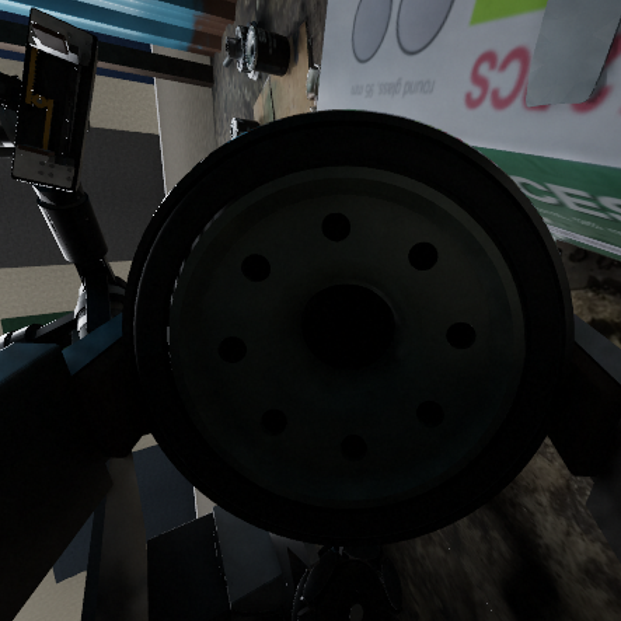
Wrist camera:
the surface at (353, 73) depth beyond the black oil filter located at (328, 338): 10.5 cm.
the surface at (233, 411) camera range: 5.7 cm.
the surface at (617, 2) or the surface at (488, 185) in front: The surface at (488, 185).
